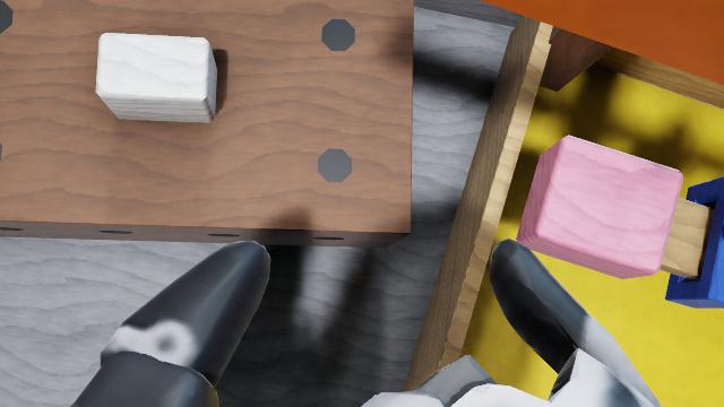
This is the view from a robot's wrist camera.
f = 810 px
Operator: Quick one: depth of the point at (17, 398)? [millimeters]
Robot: 257 mm
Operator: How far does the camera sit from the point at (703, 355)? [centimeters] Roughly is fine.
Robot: 27 cm
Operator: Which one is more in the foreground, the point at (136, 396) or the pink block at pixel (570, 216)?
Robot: the point at (136, 396)
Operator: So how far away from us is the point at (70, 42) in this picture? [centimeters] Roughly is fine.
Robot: 21 cm
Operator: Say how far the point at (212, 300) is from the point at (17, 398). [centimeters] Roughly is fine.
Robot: 17 cm
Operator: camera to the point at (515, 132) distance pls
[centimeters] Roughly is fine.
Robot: 24 cm
